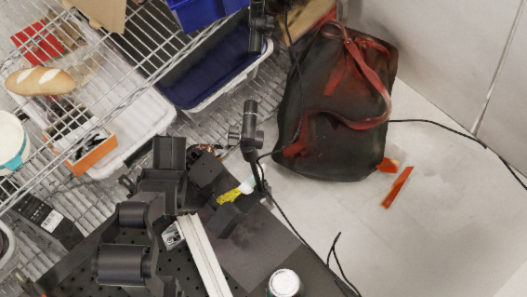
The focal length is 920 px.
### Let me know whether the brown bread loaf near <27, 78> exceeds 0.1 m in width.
no

